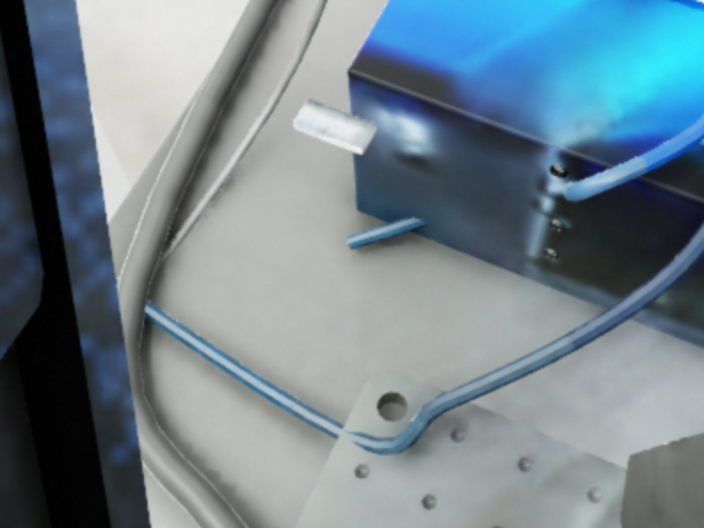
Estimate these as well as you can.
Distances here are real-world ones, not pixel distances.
Query: Checking: how far is the spot at pixel column 324, row 393 from the spot at pixel column 146, row 440?
Result: 6.6 centimetres
Query: Estimate the distance from the camera to the spot at pixel column 552, row 48.
Result: 30.3 centimetres
Query: What's the distance to the spot at pixel column 216, row 495 from the camera position?
Result: 31.6 centimetres
Query: So how far is the spot at pixel column 667, row 395 from the spot at pixel column 216, row 495?
Result: 16.8 centimetres
Query: What's the depth of the spot at pixel column 249, row 203 in this frame?
Result: 38.9 centimetres
Query: Along the viewing direction, how far away is the spot at pixel column 146, row 440?
Result: 32.8 centimetres
